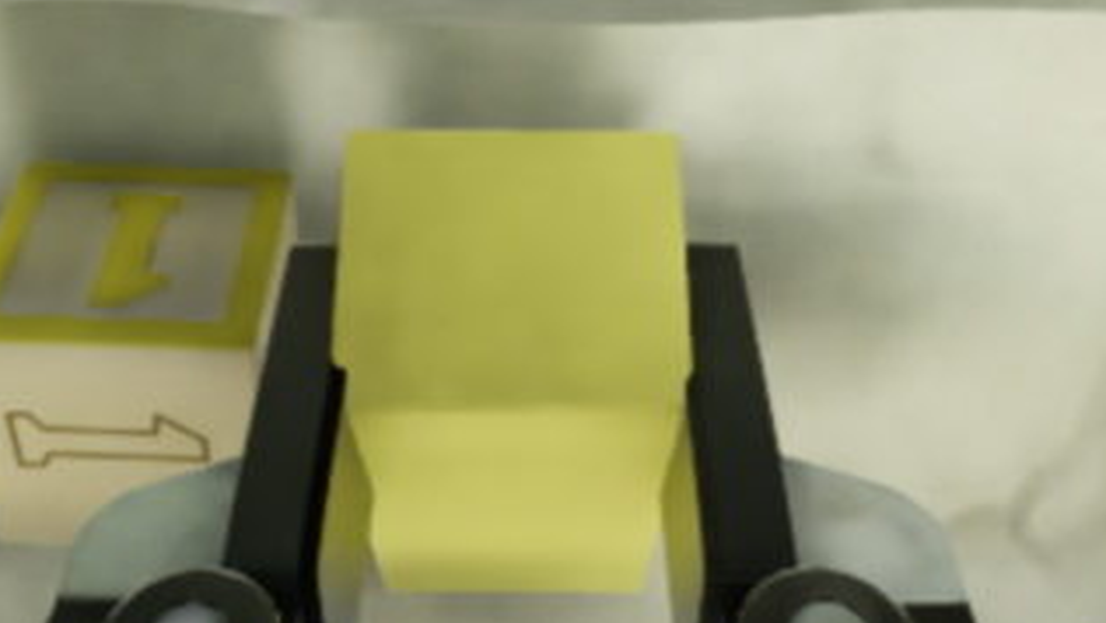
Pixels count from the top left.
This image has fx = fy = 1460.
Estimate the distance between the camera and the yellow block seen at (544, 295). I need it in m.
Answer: about 0.120 metres
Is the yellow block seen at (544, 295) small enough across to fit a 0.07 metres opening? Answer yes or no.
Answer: yes
